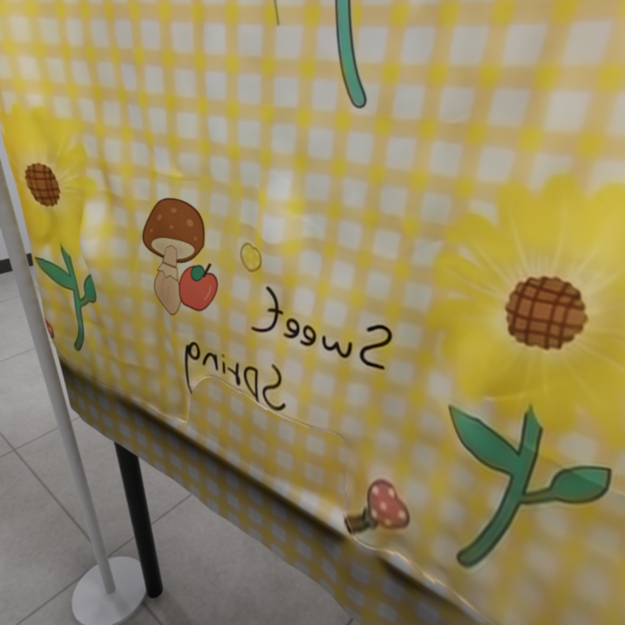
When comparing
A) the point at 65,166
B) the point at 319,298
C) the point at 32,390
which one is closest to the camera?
the point at 319,298

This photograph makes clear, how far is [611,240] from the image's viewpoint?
1.044 feet

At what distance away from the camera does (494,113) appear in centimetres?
35.0

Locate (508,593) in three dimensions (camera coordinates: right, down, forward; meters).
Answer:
(0.185, 0.264, 0.436)

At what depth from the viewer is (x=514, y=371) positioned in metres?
0.38

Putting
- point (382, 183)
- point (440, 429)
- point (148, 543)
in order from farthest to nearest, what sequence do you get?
point (148, 543) > point (440, 429) > point (382, 183)

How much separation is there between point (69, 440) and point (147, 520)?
275mm

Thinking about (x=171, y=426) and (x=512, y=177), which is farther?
(x=171, y=426)

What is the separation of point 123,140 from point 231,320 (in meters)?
0.25

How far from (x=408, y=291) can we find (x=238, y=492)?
381mm

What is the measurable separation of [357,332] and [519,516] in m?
0.22

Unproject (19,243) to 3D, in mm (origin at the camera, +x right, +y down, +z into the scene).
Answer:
(-465, -109, 737)

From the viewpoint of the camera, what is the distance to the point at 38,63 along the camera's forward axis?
1.828 ft

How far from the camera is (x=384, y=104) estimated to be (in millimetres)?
394

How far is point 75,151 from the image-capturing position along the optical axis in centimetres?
59.1

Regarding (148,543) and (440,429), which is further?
(148,543)

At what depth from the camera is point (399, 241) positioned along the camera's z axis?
16.72 inches

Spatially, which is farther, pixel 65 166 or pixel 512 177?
pixel 65 166

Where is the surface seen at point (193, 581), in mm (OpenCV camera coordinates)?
(-313, 707, 1217)

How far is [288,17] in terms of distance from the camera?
0.41 metres

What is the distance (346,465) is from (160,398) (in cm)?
30.7

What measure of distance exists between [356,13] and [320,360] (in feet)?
1.05

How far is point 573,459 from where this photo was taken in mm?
379
